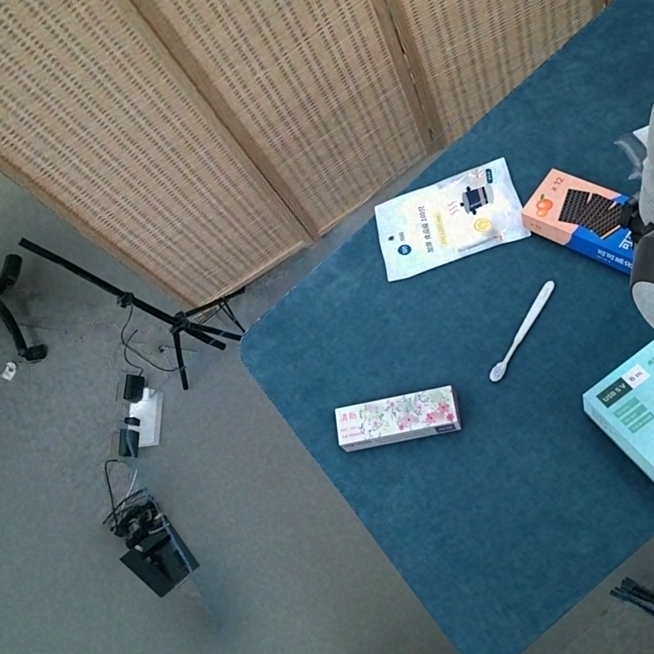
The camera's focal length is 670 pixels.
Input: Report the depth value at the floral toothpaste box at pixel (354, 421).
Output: It's 1111 millimetres away.
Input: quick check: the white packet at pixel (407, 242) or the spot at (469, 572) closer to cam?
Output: The spot at (469, 572) is nearer.
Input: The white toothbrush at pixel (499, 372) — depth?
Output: Around 1074 millimetres.
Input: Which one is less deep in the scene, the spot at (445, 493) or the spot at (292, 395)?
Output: It looks like the spot at (445, 493) is nearer.
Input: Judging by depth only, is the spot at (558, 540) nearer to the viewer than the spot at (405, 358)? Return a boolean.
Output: true
